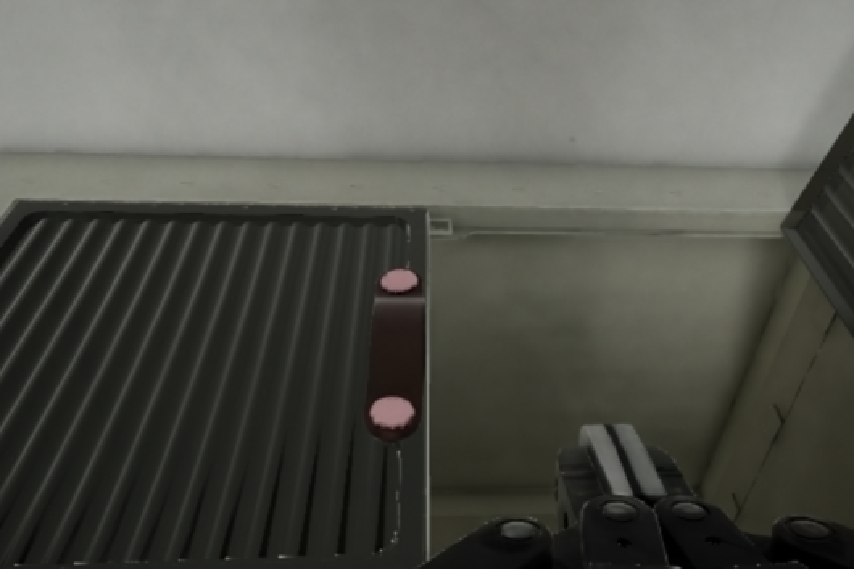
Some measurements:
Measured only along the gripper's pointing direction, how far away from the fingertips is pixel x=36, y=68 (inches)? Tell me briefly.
8.9 inches forward.
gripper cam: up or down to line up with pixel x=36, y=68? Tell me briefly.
Direction: up.
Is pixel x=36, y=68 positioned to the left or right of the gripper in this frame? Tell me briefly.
Left for pixel x=36, y=68.
